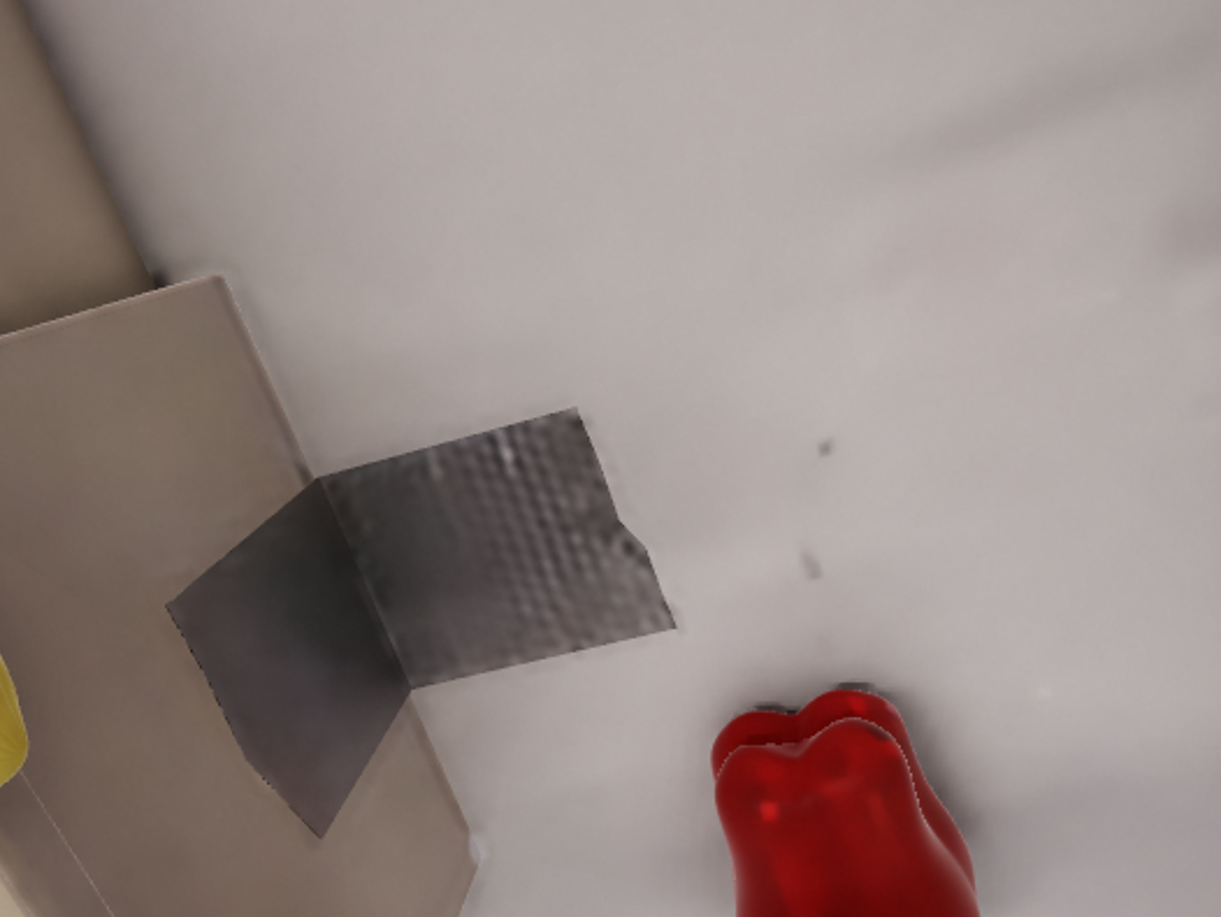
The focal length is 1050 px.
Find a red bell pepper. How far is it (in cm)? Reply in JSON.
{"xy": [818, 871], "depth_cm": 20.0}
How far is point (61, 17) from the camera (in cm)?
17.4
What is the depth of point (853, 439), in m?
0.202
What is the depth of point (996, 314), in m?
0.192
